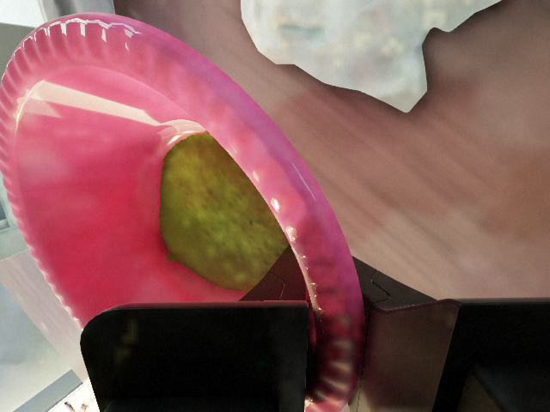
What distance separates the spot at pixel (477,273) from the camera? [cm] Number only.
13.3
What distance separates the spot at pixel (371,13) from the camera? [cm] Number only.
11.2
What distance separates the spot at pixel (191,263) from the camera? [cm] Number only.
14.5
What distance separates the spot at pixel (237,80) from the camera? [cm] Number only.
16.0
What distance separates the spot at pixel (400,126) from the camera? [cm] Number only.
13.0
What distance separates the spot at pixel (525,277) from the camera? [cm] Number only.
12.5
